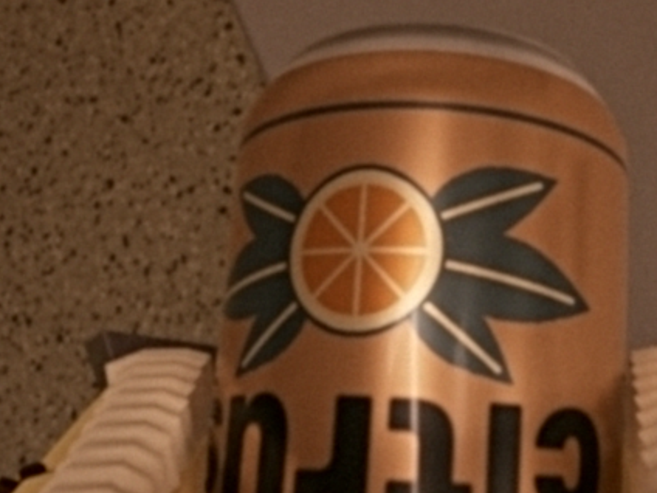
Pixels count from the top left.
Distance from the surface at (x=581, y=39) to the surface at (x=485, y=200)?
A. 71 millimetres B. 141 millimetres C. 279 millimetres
B.
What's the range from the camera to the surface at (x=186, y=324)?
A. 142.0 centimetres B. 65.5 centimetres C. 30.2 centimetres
A.
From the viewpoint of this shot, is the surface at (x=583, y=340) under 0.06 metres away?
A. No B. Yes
A.
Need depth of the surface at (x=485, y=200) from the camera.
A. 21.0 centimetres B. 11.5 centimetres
B.
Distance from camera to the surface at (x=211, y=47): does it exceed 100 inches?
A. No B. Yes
A.
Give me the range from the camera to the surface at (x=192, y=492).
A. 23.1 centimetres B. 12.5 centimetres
B.
